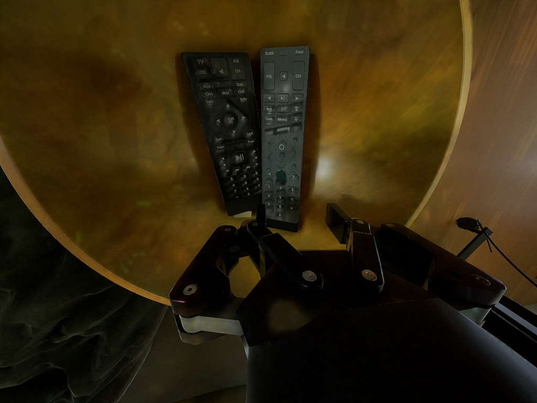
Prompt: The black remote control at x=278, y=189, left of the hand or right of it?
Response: left

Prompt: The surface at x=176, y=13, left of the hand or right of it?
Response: left

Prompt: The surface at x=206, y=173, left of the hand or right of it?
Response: left

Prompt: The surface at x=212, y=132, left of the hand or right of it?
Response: left

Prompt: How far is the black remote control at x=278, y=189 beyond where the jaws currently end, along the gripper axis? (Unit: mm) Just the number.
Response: 35

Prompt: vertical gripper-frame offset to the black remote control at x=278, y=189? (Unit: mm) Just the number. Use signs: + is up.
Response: +11

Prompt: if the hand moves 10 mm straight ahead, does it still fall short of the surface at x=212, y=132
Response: Yes.

